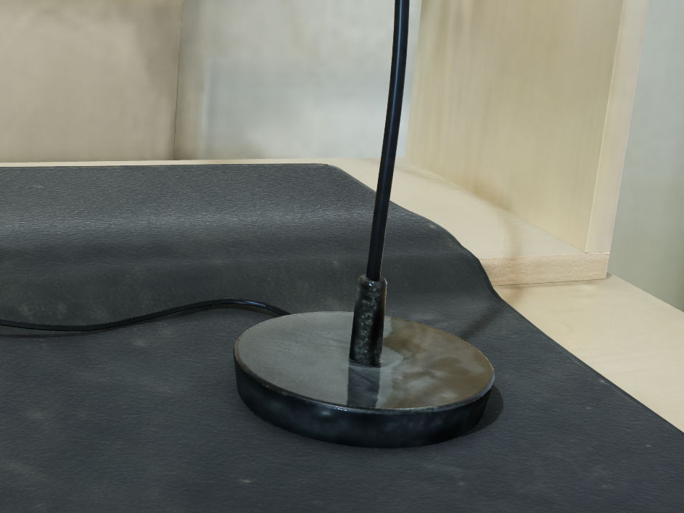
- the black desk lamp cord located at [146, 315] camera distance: 72 cm
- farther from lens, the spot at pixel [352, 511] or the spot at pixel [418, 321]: the spot at pixel [418, 321]
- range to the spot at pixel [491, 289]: 82 cm
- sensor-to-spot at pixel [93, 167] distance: 95 cm
